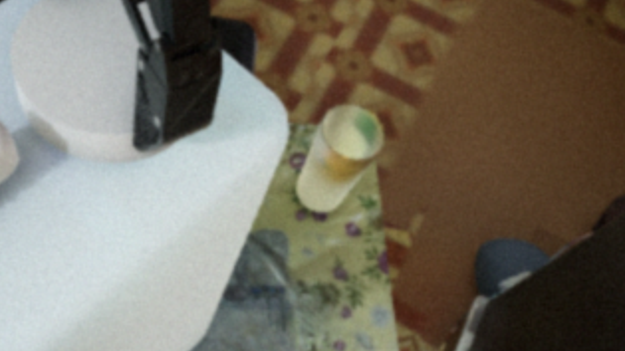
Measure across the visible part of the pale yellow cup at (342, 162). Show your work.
True size ≈ 6.1 cm
Endpoints: (313, 140), (360, 176)
Size in pixels = √((360 − 313)² + (176 − 140)²) = 59 px
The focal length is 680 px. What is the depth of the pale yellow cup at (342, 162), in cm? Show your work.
Distance from the camera = focal length × true size ÷ size in pixels = 680 × 6.1 ÷ 59 = 70.3 cm
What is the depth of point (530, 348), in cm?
117.8
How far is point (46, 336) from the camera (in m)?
0.30
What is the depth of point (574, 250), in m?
1.21
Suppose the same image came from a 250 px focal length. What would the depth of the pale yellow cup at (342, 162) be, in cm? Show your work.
Distance from the camera = focal length × true size ÷ size in pixels = 250 × 6.1 ÷ 59 = 25.8 cm
